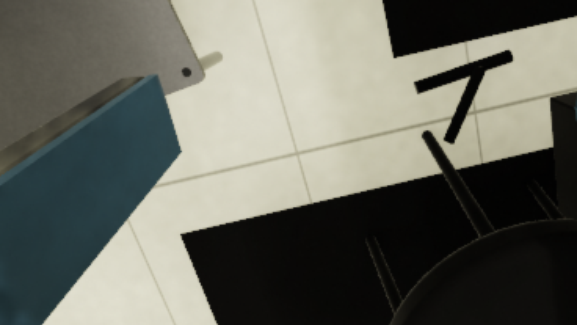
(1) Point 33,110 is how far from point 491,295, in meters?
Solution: That's roughly 0.624 m.
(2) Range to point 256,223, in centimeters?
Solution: Roughly 98.2 cm from the viewpoint.
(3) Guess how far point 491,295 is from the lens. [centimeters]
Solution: Estimated at 44.9 cm.
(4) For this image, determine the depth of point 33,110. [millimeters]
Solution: About 613 mm from the camera.
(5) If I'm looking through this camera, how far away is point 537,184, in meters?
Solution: Its depth is about 0.849 m.
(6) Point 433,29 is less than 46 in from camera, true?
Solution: yes
